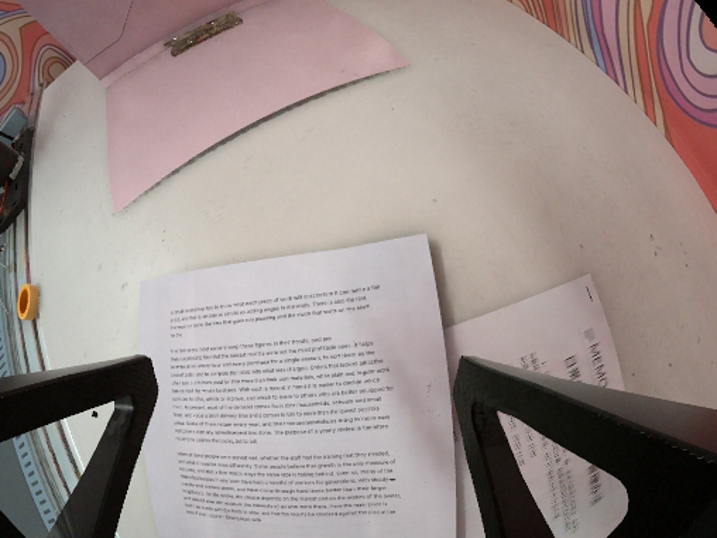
Check whether the end effector's approach axis comes within 4.9 cm of the spot at <408, 458>. Answer: nope
Which one is closer to the fingertips here, the spot at <364, 2> or the orange tape ring? Answer: the orange tape ring
How deep is the spot at <408, 458> relative to the fingertips, in the gripper's pointing direction in centimeters? Answer: 6 cm
